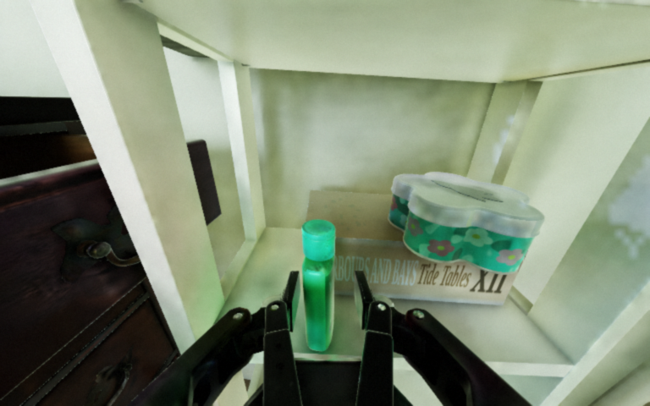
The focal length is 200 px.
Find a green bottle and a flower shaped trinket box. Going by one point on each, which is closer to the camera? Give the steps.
Green bottle: at (322, 245), depth ~ 12.9 cm
Flower shaped trinket box: at (427, 241), depth ~ 15.6 cm
Depths: 12.9 < 15.6
Closer to the camera: green bottle
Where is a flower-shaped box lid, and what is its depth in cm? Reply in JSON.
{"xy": [474, 208], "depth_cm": 14.3}
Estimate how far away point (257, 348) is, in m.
0.110
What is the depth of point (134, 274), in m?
0.158
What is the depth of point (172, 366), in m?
0.082
